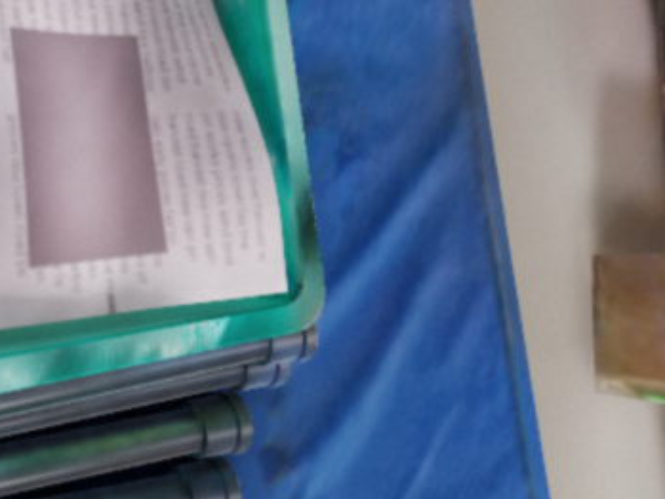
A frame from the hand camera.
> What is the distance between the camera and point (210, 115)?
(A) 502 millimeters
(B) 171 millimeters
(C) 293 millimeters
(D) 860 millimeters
C
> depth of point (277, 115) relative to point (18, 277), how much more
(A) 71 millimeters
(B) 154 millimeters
A
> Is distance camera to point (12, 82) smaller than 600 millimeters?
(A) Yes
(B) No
A
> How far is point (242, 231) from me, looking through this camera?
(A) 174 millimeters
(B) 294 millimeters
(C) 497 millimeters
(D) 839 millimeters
B
